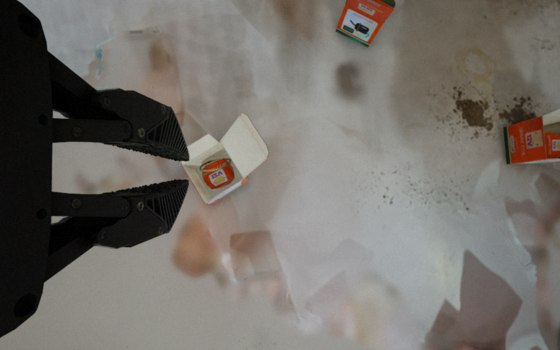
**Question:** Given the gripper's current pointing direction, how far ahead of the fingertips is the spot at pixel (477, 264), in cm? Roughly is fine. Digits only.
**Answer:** 14

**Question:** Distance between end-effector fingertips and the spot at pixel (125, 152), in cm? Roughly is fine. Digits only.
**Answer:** 16

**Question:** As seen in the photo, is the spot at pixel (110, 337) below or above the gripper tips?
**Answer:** below

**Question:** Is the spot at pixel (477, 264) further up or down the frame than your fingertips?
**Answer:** down

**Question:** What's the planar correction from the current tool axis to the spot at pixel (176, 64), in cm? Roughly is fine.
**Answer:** left: 7, then up: 14

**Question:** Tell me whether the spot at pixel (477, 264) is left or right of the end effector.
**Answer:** right

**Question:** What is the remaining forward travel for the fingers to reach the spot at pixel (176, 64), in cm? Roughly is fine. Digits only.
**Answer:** 12

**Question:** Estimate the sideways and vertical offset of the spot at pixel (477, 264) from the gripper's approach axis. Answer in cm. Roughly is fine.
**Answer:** right: 31, then down: 11

